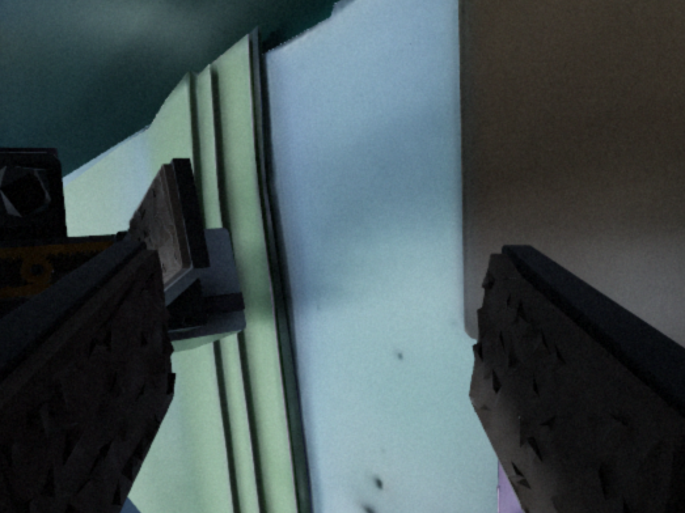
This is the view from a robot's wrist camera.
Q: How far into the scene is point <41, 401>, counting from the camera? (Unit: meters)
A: 0.043 m
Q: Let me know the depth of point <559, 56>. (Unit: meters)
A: 0.162 m
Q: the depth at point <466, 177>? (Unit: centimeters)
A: 19.0 cm
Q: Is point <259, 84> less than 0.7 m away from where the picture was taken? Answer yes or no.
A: yes
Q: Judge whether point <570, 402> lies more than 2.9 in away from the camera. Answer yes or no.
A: no
